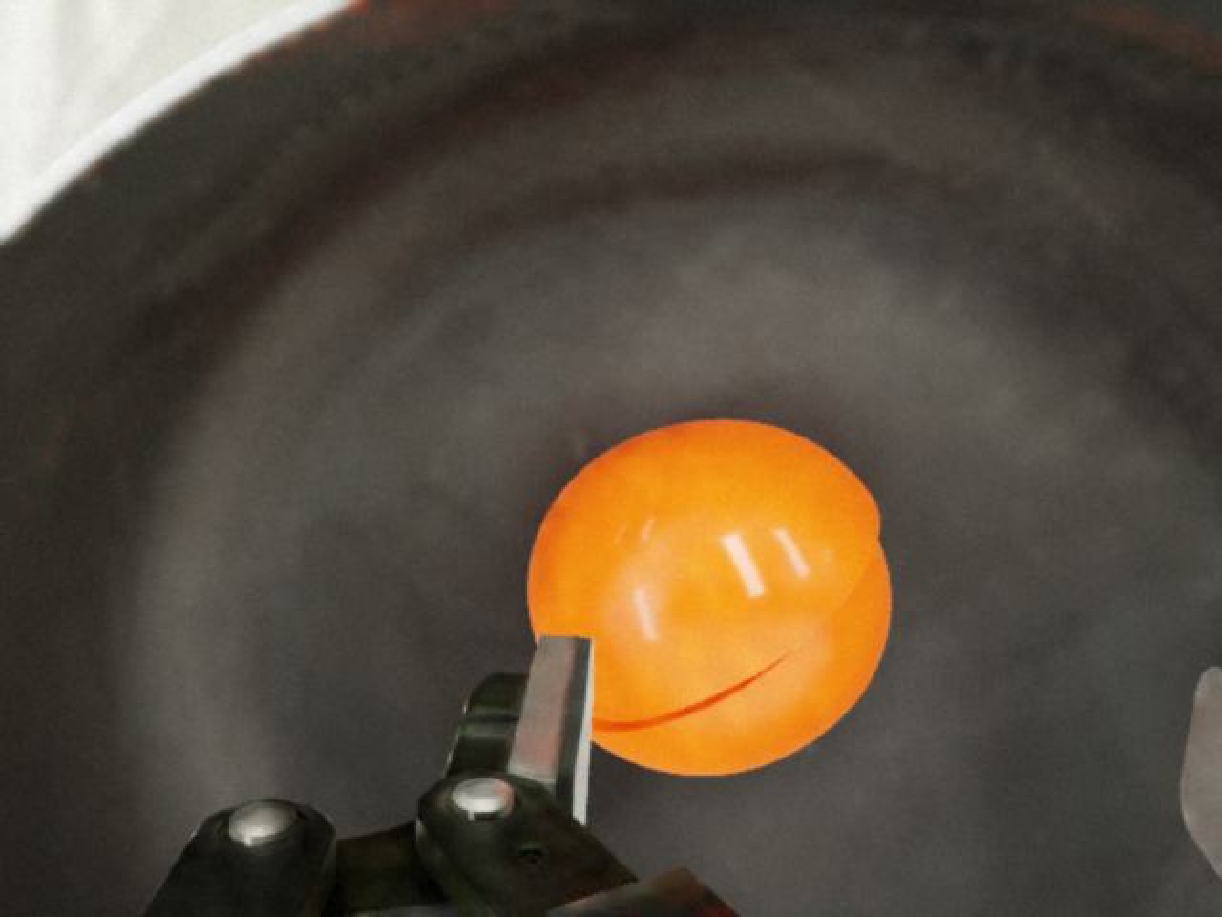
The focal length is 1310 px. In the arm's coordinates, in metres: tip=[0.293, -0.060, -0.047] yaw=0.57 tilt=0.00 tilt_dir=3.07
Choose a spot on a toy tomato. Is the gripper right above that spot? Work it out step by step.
Toy tomato: at (730, 554)
Where the gripper would land: (854, 622)
Offset right in the image ≈ -0.019 m
Offset up in the image ≈ 0.011 m
Image right, in the arm's axes = (cos(yaw), sin(yaw)) = (cos(0.57), sin(0.57)) = (0.842, 0.540)
Image up, in the arm's axes = (-sin(yaw), cos(yaw)) = (-0.540, 0.842)
Move = offset right × image right + offset up × image up = -0.019 × (0.842, 0.540) + 0.011 × (-0.540, 0.842) = (-0.022, -0.001) m
Goal = tip + move = (0.293, -0.060) + (-0.022, -0.001) = (0.271, -0.061) m
Distance to move = √((-0.022)² + (-0.001)²) = 0.022 m
Lined up (within 0.02 m)? 0.022 ≥ 0.02, so no
